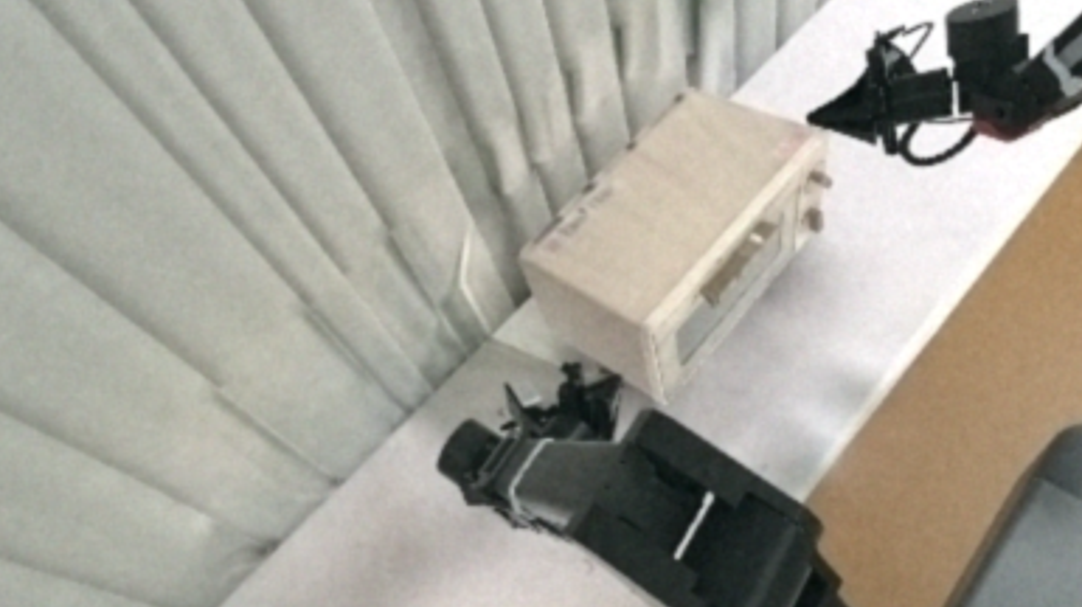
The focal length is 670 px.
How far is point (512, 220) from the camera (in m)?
0.962
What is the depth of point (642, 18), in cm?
92.8
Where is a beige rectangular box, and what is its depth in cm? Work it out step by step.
Pixel: (667, 259)
Opposite edges: (576, 346), (781, 117)
Apparent size = √((781 - 576)² + (346 - 117)²) = 307 px
True size ≈ 38.9 cm
Depth = focal length × true size / apparent size = 670 × 38.9 / 307 = 84.9 cm
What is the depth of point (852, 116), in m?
0.812
